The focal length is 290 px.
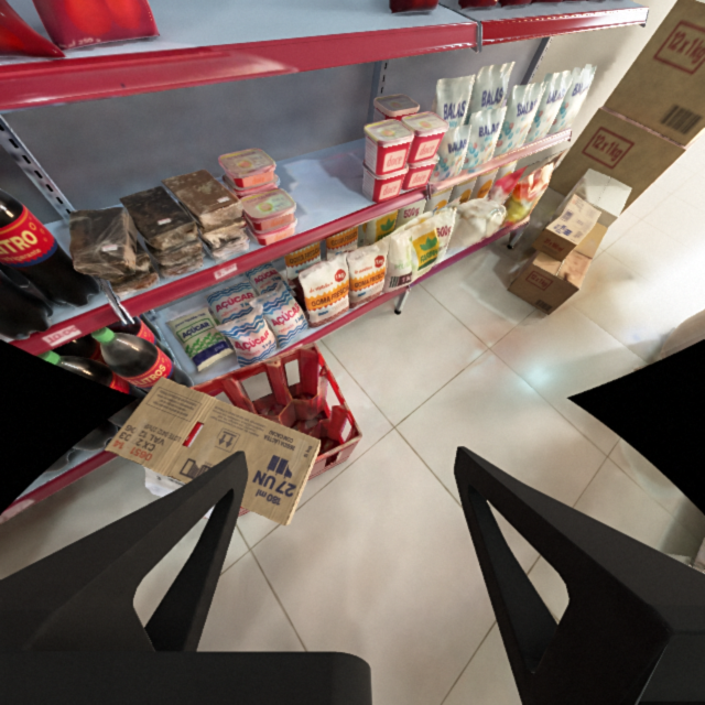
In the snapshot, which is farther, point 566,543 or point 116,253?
point 116,253

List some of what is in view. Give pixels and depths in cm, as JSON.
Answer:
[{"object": "brown cardboard box", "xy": [564, 278], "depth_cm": 132.1}, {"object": "tall tub", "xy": [422, 123], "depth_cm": 74.5}, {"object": "red plastic crate", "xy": [310, 391], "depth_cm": 110.3}, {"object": "sugar bag", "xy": [205, 348], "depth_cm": 90.9}, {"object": "wrapped block", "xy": [111, 250], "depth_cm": 48.6}, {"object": "flat tub", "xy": [282, 209], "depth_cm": 64.8}]

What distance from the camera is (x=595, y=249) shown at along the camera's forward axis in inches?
58.37

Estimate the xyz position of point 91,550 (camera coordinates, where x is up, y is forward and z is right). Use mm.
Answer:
(-42, 62, -56)

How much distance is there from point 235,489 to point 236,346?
804 millimetres

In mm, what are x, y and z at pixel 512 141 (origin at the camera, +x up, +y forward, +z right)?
(737, 1013, 560)

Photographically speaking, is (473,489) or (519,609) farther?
(473,489)

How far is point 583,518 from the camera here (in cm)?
6.9

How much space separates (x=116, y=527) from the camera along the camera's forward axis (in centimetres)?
7.0

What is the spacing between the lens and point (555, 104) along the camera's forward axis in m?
1.038

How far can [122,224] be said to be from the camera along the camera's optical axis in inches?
20.31

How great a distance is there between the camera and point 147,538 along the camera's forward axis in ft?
0.220

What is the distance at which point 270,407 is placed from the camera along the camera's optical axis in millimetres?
1073

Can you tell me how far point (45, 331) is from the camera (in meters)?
0.520

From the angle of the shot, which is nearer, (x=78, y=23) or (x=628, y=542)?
(x=628, y=542)

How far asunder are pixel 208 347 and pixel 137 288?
1.169 ft

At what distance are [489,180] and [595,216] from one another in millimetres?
561

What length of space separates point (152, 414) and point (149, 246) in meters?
0.332
